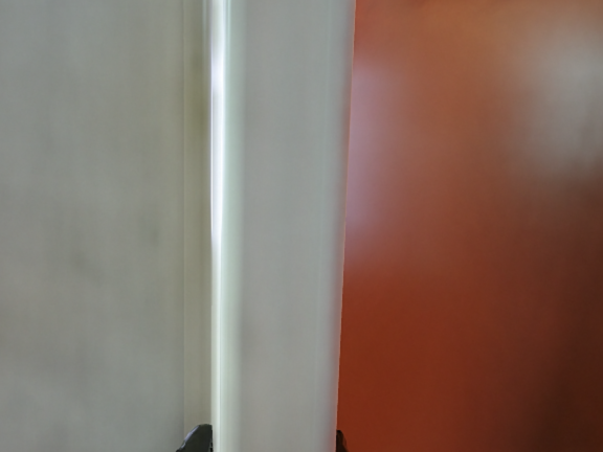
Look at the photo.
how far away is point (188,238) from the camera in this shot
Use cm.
roughly 9.7 cm
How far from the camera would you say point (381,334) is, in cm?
roughly 16.4 cm
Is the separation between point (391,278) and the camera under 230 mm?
yep
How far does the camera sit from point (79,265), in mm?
roughly 99 mm
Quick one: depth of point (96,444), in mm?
roughly 105 mm
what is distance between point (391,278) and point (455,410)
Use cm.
roughly 4.4 cm
